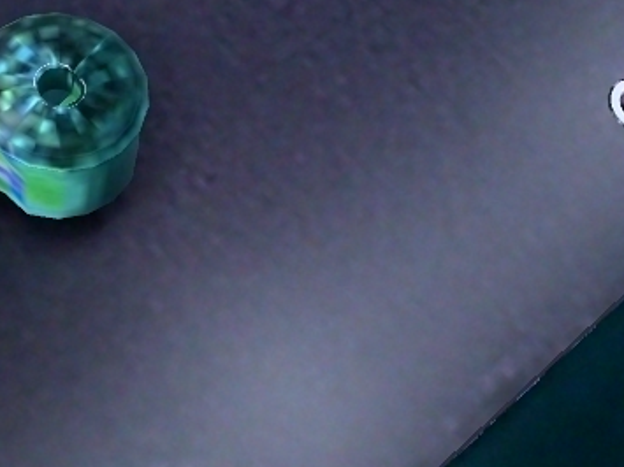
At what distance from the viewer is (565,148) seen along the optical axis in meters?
0.160

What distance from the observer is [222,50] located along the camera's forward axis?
6.07 inches

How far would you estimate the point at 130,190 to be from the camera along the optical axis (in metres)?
0.144

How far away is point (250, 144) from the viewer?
0.150 meters

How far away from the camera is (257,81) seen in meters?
0.153

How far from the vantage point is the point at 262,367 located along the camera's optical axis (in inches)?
5.45

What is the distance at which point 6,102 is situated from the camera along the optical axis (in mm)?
125

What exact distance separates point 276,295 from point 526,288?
3.1cm

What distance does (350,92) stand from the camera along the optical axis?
0.156 meters

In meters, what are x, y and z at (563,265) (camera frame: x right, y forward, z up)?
(0.030, 0.153, -0.004)

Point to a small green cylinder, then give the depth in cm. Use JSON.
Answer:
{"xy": [46, 129], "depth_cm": 12.5}

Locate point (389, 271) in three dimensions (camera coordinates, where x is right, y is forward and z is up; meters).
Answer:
(0.009, 0.147, -0.005)
